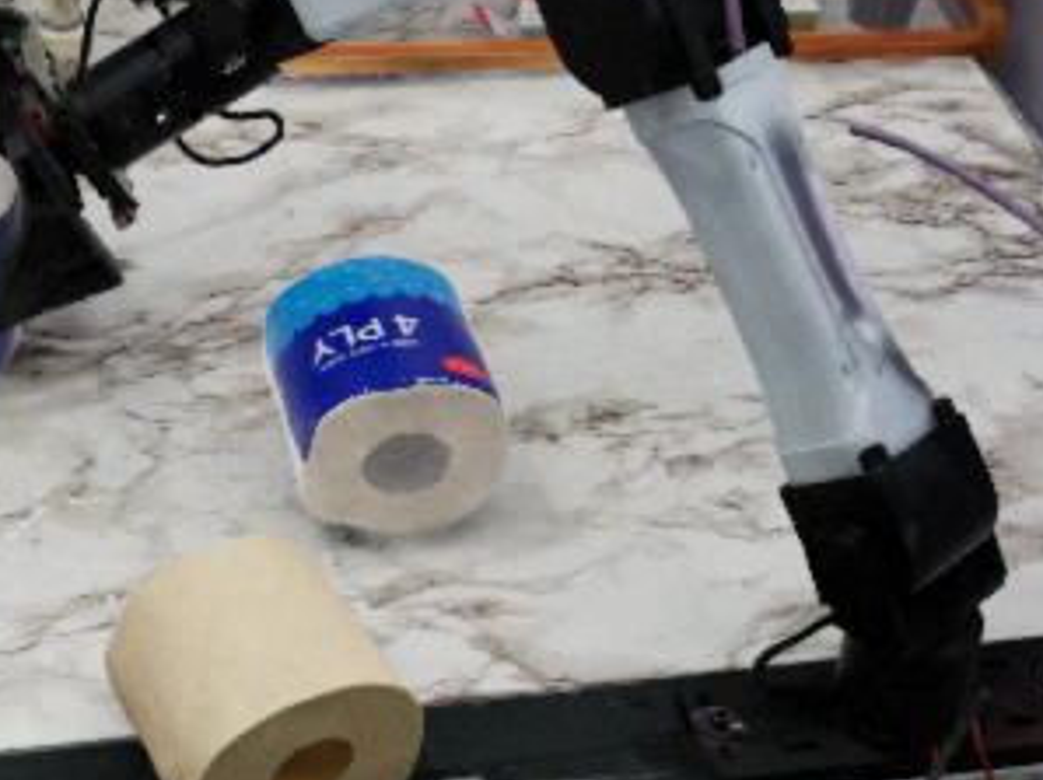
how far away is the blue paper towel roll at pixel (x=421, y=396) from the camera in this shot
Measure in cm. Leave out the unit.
156
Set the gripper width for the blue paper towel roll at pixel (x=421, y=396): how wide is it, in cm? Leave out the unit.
11
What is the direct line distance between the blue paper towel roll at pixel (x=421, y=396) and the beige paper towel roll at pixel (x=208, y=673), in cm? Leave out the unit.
23
